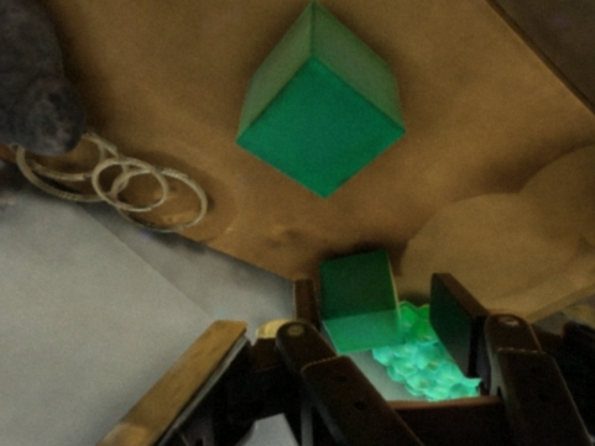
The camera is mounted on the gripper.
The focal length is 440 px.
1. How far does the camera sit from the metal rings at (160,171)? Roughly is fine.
approximately 15 centimetres
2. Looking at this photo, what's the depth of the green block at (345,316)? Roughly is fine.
approximately 17 centimetres
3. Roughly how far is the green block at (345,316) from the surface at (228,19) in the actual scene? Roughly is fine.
approximately 11 centimetres
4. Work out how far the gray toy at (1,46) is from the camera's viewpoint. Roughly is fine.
approximately 10 centimetres
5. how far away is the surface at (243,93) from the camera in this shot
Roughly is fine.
approximately 13 centimetres
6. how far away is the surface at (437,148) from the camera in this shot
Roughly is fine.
approximately 15 centimetres
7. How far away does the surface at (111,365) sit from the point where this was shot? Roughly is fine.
approximately 12 centimetres
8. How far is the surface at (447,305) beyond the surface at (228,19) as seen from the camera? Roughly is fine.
approximately 3 centimetres
